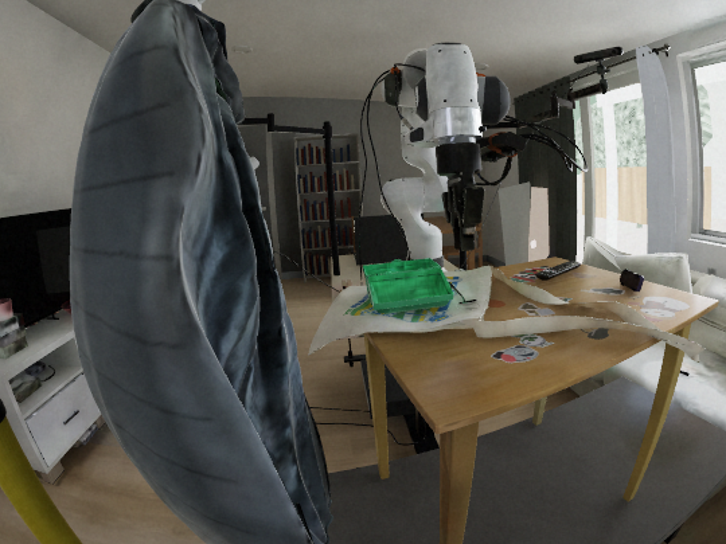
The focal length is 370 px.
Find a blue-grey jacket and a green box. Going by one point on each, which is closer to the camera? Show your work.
Blue-grey jacket: at (140, 216), depth ≈ 24.0 cm
Green box: at (397, 285), depth ≈ 66.9 cm
Depths: 24.0 < 66.9
Closer: blue-grey jacket
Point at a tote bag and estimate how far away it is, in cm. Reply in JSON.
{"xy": [344, 308], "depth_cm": 66.4}
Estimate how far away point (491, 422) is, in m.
1.64
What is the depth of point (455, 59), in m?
0.55
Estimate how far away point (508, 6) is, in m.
1.86
